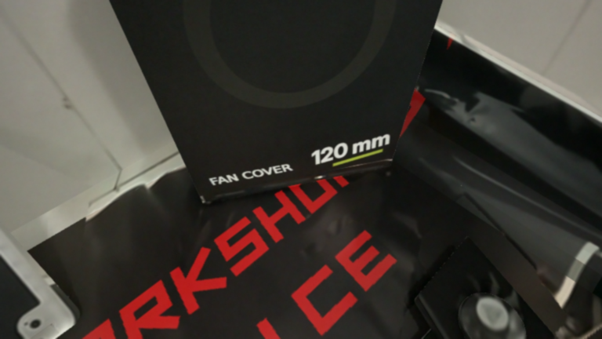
Is pixel x=501, y=321 out past 100mm from the camera? Answer yes or no.
Yes
What's the camera's distance to pixel x=158, y=46?
Roughly 227mm
Please report the distance between the lens and pixel x=476, y=191.
Roughly 377mm
Work out whether pixel x=440, y=139 or pixel x=63, y=323 is the more distant one.
Pixel x=440, y=139
Check whether the distance from the camera to pixel x=376, y=56 exceeds 200mm. Answer yes or no.
Yes
How far does pixel x=537, y=196 lie from the point of view of this shot?
Roughly 352mm
How far do you reckon pixel x=476, y=191 is from pixel x=440, y=139?
Roughly 76mm
